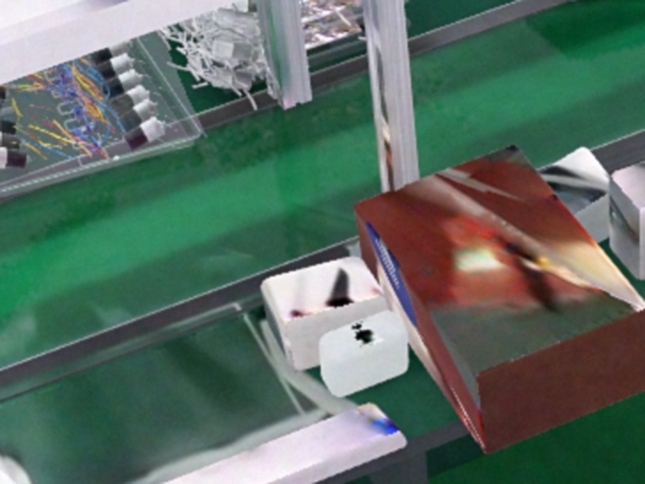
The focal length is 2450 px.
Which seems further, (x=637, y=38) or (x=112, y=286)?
(x=637, y=38)

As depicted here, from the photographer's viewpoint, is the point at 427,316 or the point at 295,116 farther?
the point at 295,116

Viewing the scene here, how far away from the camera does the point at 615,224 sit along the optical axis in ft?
9.98

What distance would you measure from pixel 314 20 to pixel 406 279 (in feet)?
2.15

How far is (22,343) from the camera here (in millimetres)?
3064

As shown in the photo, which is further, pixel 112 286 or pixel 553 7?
pixel 553 7

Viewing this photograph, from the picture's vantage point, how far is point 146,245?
125.17 inches

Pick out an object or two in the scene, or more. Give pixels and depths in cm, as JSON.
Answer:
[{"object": "reddish-brown box", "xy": [470, 242], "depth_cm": 293.6}, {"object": "aluminium post", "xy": [280, 62], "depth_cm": 330.3}]

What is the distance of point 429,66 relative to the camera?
3403 millimetres

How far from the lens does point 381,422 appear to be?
2.87 m

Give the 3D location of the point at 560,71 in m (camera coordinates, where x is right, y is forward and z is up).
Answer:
(0.326, 3.371, 0.233)

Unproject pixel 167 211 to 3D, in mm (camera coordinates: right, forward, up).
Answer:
(-204, 3225, 40)

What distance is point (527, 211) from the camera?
296.7 centimetres

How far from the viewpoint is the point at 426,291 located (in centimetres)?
287.9

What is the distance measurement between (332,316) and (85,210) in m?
0.46

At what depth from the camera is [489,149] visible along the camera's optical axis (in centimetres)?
326.3

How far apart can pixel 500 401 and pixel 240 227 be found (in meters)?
0.53

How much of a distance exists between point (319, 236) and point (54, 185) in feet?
1.25
